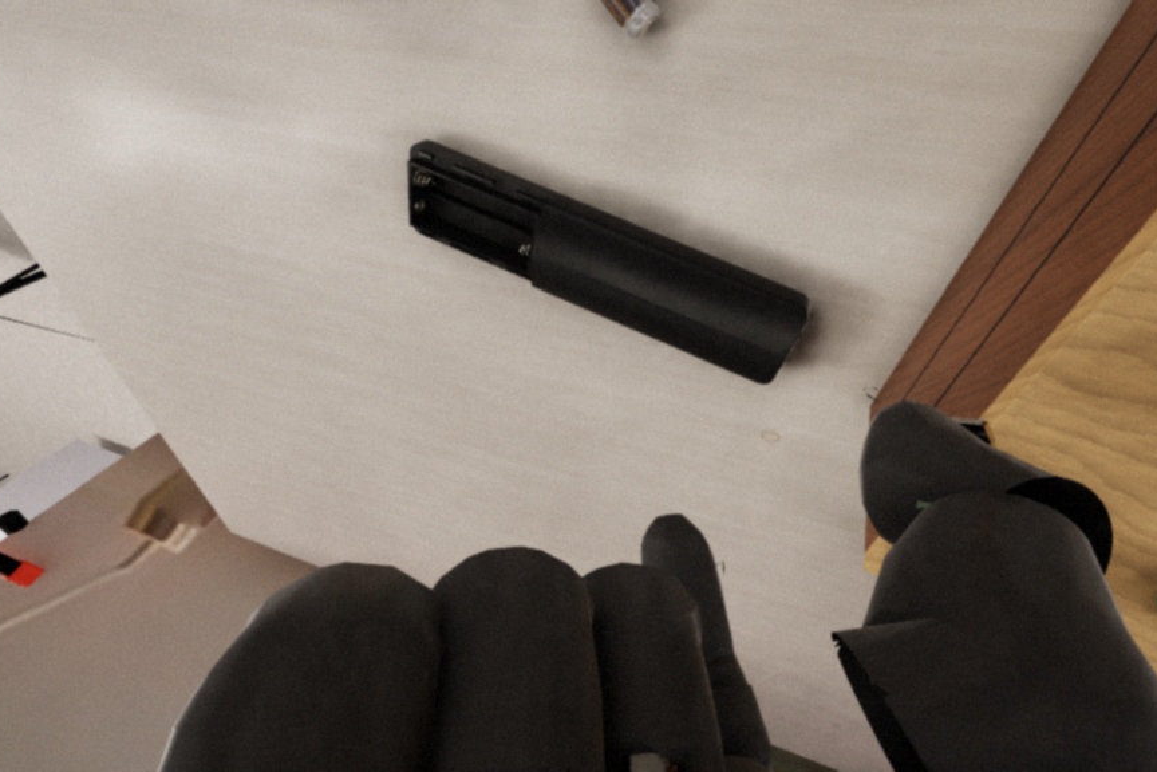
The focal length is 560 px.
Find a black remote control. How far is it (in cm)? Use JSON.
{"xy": [560, 251], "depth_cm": 19.2}
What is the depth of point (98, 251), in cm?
32.0
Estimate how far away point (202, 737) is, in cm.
3.6
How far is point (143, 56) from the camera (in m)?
0.22
